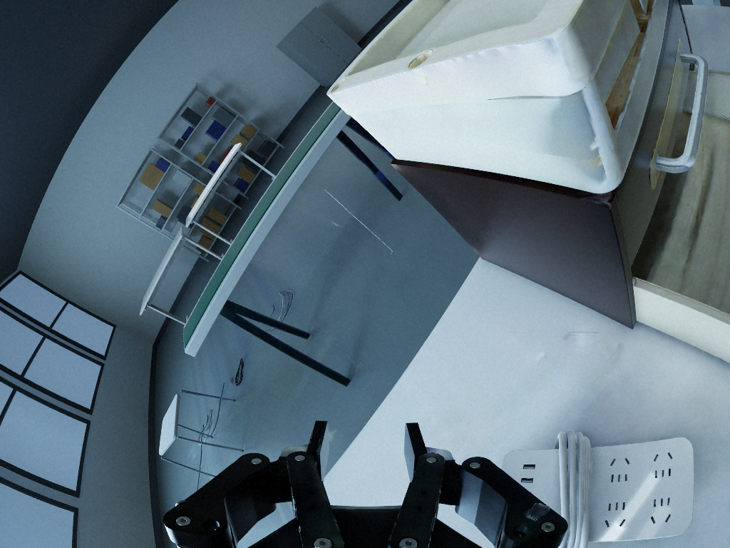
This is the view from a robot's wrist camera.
**Are my finger tips less than 6 inches off from the point at column 403, row 90?**
nope

**Are my finger tips less than 20 inches off from the point at column 487, row 251?**
yep

**Are my finger tips less than 5 inches off from the point at column 597, row 388?**
nope

